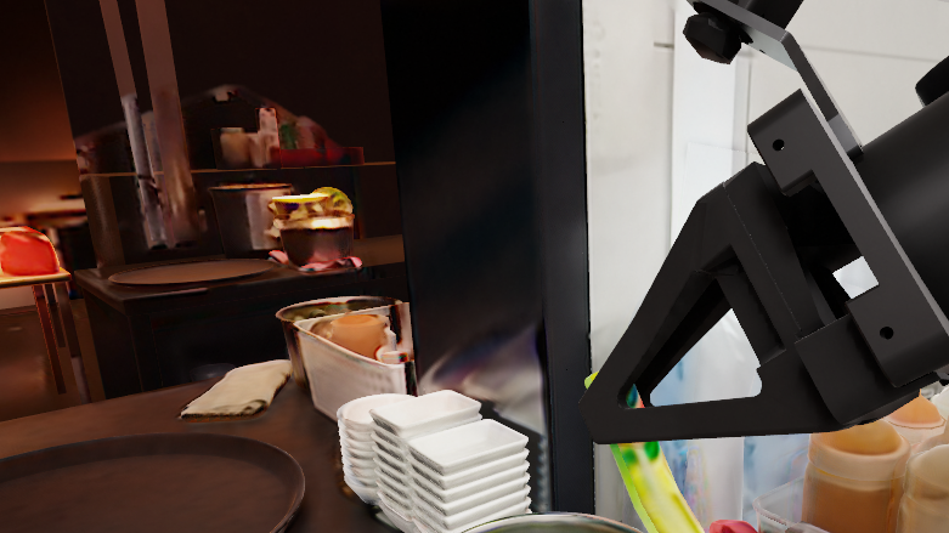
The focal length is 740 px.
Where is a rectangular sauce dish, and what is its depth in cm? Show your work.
Position in the image: (439, 404)
Edges: (378, 425), (474, 400)
Size in pixels = sqrt((474 - 378)**2 + (425 - 400)**2) = 99 px
Real size ~ 8.1 cm
Depth = focal length * real size / size in pixels = 740 * 8.1 / 99 = 60.5 cm
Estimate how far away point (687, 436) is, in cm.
20.3
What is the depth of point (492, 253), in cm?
57.3
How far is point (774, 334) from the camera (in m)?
0.185
